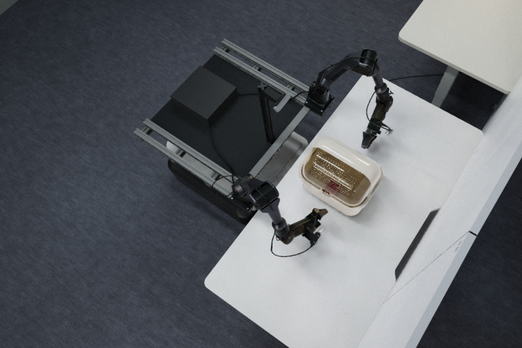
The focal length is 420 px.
- What is the width of the box seen at x=350, y=174? Reply in plain English.
- Best guess: 0.33 meters.
